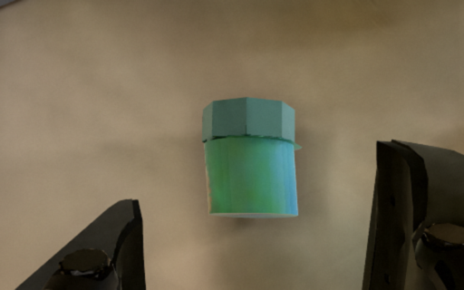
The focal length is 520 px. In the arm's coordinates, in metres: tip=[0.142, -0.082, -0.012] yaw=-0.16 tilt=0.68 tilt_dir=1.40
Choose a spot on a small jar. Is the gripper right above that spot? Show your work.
Small jar: at (254, 169)
Where the gripper would land: (245, 243)
Offset right in the image ≈ 0.002 m
Offset up in the image ≈ 0.015 m
Image right, in the arm's axes = (cos(yaw), sin(yaw)) = (cos(-0.16), sin(-0.16)) = (0.987, -0.159)
Image up, in the arm's axes = (-sin(yaw), cos(yaw)) = (0.159, 0.987)
Move = offset right × image right + offset up × image up = 0.002 × (0.987, -0.159) + 0.015 × (0.159, 0.987) = (0.004, 0.014) m
Goal = tip + move = (0.142, -0.082) + (0.004, 0.014) = (0.146, -0.068) m
Distance to move = √(0.004² + 0.014²) = 0.015 m
Lined up (within 0.02 m)? 0.015 < 0.02, so yes
